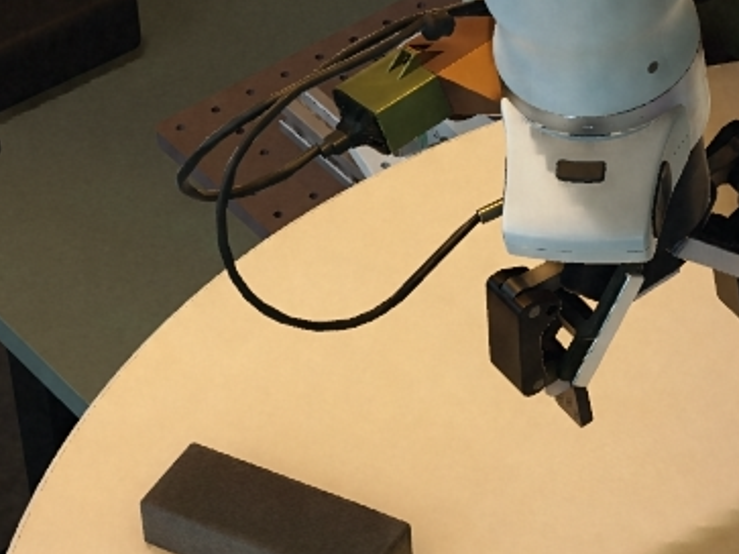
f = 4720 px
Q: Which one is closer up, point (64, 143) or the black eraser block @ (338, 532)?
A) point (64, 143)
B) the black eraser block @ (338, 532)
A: B)
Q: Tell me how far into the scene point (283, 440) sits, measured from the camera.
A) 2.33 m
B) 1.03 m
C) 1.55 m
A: A)
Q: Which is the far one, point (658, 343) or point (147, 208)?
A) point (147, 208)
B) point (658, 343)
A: A)
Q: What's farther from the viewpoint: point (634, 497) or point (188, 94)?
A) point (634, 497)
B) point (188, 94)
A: B)
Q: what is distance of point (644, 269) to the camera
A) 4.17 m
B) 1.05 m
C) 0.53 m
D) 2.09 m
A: D)
